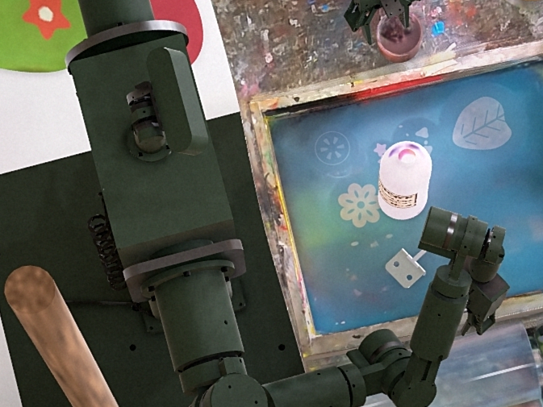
1. Tell me the distance from the viewpoint to the white plastic bottle @ (395, 184).
A: 19.3 ft B: 9.5 ft C: 13.5 ft D: 6.6 ft
C
2. Which of these is closer to the viewer: the spot at (469, 295) or the spot at (236, 164)?
A: the spot at (236, 164) B: the spot at (469, 295)
B
3. What's the camera depth reading for the spot at (415, 267)?
A: 14.0 ft B: 45.1 ft C: 81.0 ft D: 25.1 ft
A
4. Can you tell me which is farther away, the spot at (427, 103) or the spot at (177, 313)?
A: the spot at (427, 103) B: the spot at (177, 313)
A
5. Between the spot at (415, 267) and the white plastic bottle @ (395, 184), what's the distance?
A: 0.7 ft B: 0.4 ft
A
6. Can you measure the spot at (427, 103) to the spot at (446, 145)?
A: 0.3 ft B: 0.2 ft
A
7. Find the real distance, not the image one, between the spot at (542, 213) and the spot at (236, 164).
A: 2.1 ft B: 1.4 ft
A
